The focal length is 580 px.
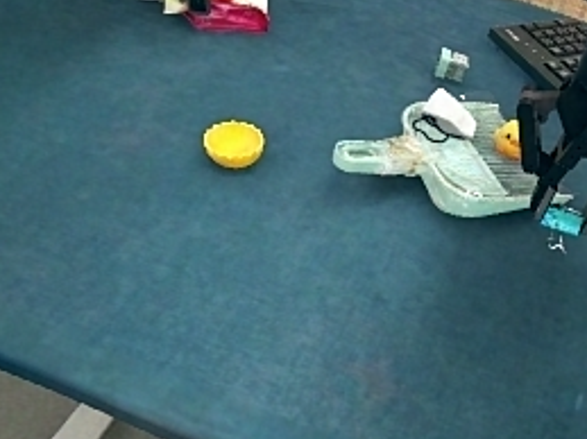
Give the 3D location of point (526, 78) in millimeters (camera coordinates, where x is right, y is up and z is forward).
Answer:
(270, 166, 640)

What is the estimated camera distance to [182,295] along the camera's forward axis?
0.43 metres

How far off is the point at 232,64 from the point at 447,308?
35.0cm

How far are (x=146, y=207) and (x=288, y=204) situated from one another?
0.11 meters

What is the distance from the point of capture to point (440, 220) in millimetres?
479

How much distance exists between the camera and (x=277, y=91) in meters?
0.60

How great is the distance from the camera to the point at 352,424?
1.168 ft

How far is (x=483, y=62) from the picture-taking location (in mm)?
659

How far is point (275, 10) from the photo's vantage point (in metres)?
0.71

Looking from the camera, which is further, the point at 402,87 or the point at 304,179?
the point at 402,87

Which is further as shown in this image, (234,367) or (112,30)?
(112,30)

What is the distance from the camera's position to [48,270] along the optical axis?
17.47 inches

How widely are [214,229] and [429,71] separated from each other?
0.32 meters

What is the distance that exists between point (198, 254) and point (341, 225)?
109 millimetres

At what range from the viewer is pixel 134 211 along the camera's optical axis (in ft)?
1.58

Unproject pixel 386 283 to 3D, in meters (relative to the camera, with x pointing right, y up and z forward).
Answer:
(0.071, -0.049, 0.432)
